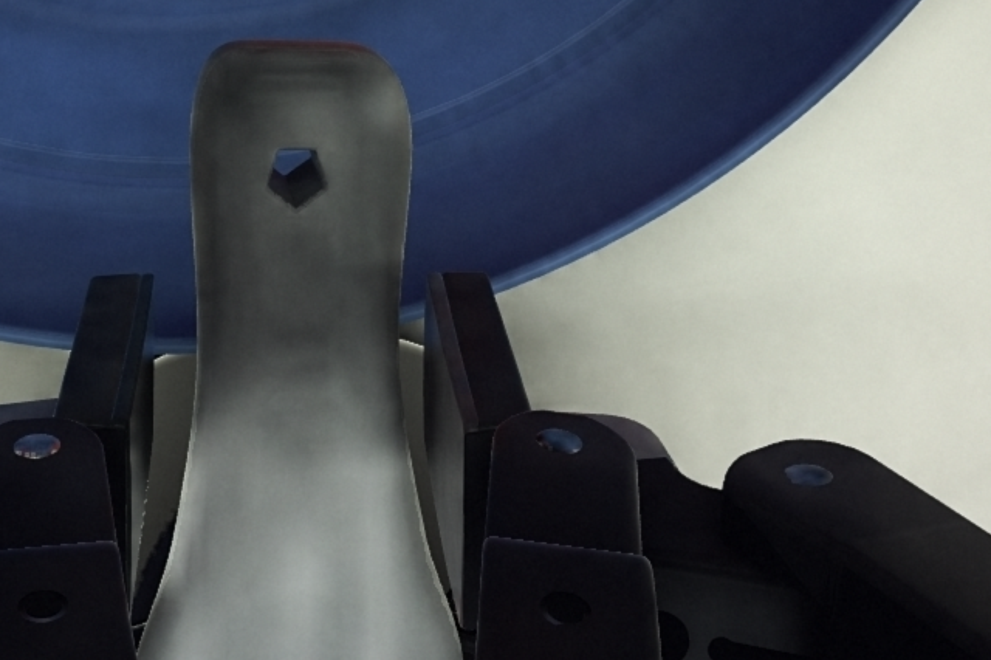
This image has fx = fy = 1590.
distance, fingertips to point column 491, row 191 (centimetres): 6.3
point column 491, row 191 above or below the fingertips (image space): above
